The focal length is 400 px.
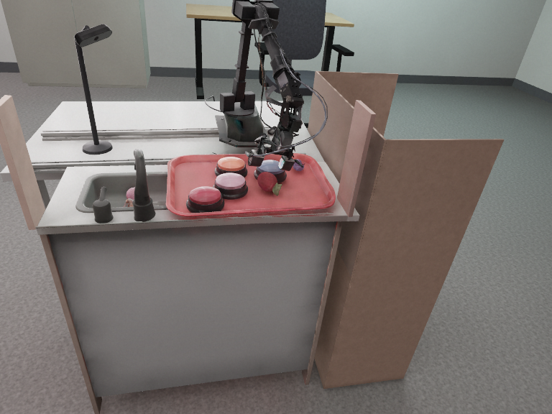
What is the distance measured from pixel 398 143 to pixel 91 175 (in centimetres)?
76.1

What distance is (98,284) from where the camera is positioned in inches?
37.71

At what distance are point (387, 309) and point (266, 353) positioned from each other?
1.309ft

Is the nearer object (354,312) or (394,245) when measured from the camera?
(394,245)

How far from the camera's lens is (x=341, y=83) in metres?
1.351

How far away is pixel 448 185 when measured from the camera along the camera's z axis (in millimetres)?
961

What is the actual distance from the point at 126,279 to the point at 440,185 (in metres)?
0.797

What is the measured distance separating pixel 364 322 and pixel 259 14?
89.8 cm

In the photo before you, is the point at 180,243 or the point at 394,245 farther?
the point at 394,245

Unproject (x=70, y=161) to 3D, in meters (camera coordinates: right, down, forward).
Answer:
(-0.555, -0.123, 1.069)

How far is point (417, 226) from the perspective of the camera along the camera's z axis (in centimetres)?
101.7

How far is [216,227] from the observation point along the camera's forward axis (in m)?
0.933

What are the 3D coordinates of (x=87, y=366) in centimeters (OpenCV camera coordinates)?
(-52.9, 44.8, 110.8)

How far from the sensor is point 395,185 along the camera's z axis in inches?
36.65

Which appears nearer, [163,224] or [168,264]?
[163,224]

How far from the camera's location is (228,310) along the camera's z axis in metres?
1.095

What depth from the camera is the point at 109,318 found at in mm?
1025
